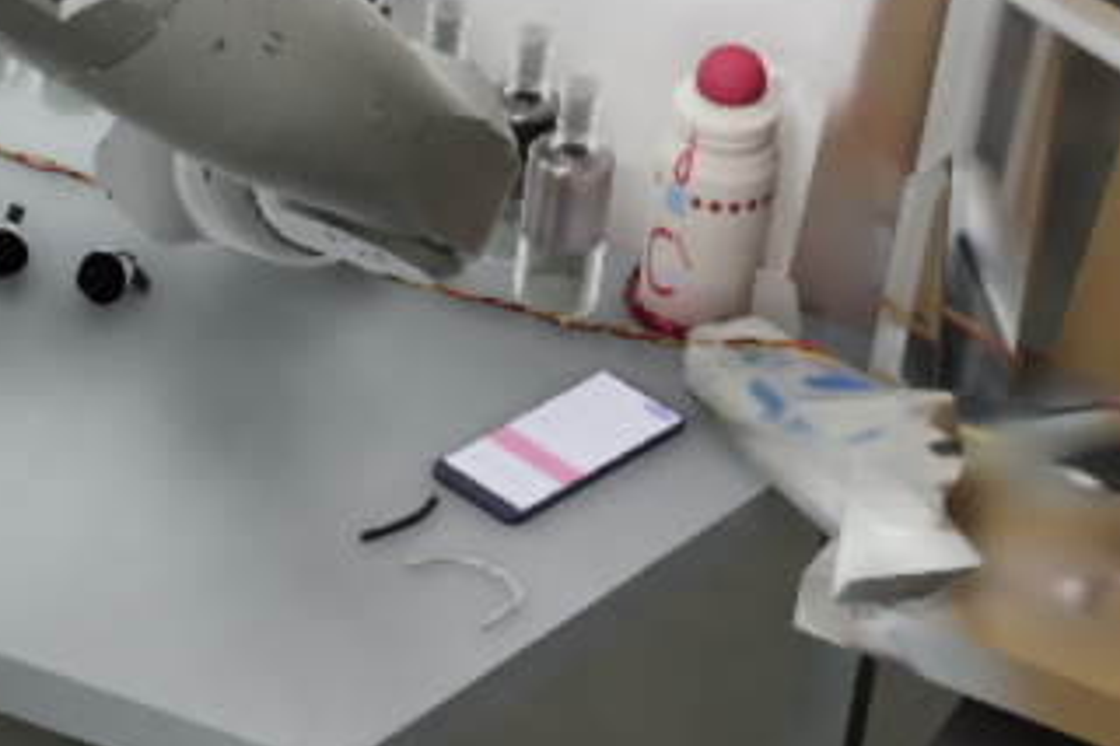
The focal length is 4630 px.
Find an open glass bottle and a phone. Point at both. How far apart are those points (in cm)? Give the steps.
Open glass bottle: pixel (575, 180), depth: about 279.5 cm
Phone: pixel (565, 457), depth: about 272.5 cm
Gap across the image: about 16.6 cm
Depth gap = 279.5 - 272.5 = 7.0 cm
Straight-line distance = sqrt(gap across the image^2 + depth gap^2) = sqrt(16.6^2 + 7.0^2) = 18.0 cm
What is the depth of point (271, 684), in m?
2.532
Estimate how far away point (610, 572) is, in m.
2.651
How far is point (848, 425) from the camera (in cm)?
273.3
